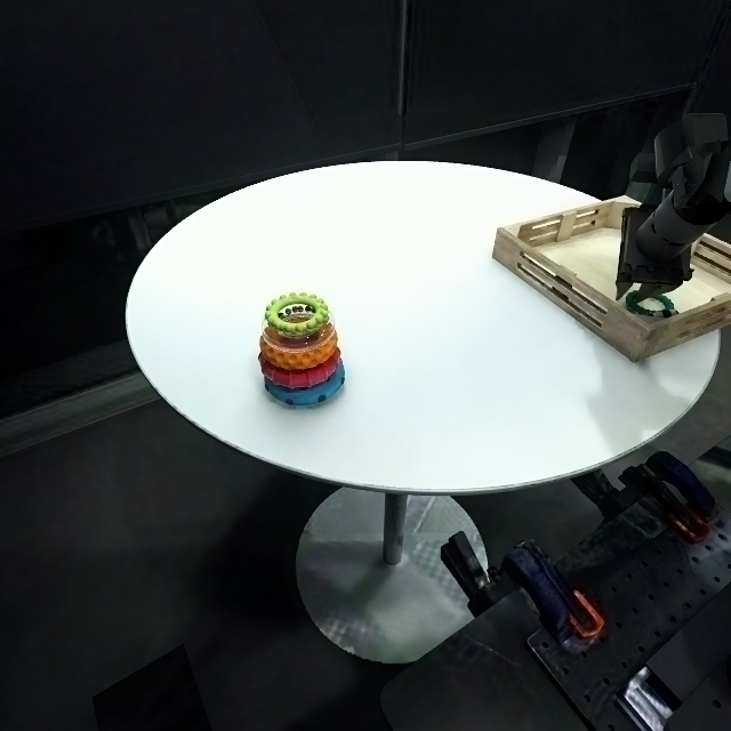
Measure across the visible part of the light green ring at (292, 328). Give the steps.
True size ≈ 6.7 cm
Edges: (265, 316), (327, 311)
Size in the image = sqrt((327 - 265)^2 + (316 - 311)^2) = 62 px
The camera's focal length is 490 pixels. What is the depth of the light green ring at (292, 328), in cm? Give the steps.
Distance from the camera = focal length * true size / size in the image = 490 * 6.7 / 62 = 53.0 cm
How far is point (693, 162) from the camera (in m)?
0.47
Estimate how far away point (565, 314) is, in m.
0.70
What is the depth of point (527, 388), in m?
0.59
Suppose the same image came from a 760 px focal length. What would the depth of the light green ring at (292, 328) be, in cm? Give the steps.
Distance from the camera = focal length * true size / size in the image = 760 * 6.7 / 62 = 82.1 cm
